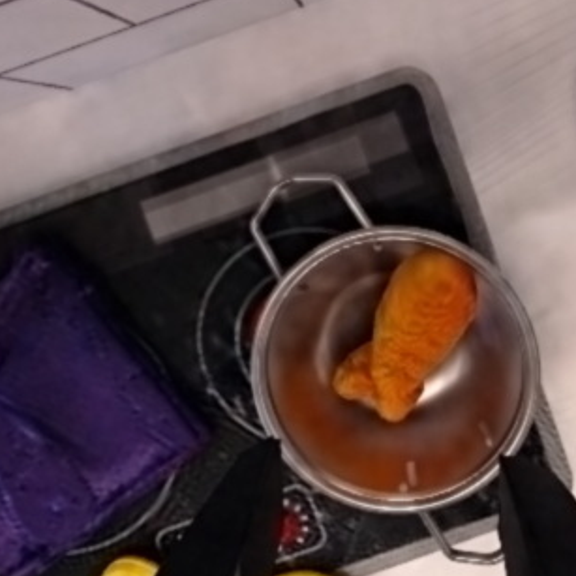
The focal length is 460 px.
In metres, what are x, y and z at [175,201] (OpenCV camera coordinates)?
(-0.042, -0.037, 0.197)

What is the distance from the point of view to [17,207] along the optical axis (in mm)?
212

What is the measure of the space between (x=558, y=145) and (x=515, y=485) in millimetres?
125

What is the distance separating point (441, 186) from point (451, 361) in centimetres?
6.9

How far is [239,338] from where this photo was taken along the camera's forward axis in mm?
208

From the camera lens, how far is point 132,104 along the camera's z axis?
0.193 metres

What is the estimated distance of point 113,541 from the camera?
247mm

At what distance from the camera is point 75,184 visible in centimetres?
20.4

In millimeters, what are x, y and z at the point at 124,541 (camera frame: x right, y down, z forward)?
(-60, 96, 246)

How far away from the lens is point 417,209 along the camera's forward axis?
175 millimetres

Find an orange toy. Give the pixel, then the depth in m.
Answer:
[428,325], 0.148 m

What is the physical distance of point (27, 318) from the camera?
21.4 centimetres

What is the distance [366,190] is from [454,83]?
55mm

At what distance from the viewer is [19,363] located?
22.0cm

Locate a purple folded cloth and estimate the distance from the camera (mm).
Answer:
(4, 449), 233 mm
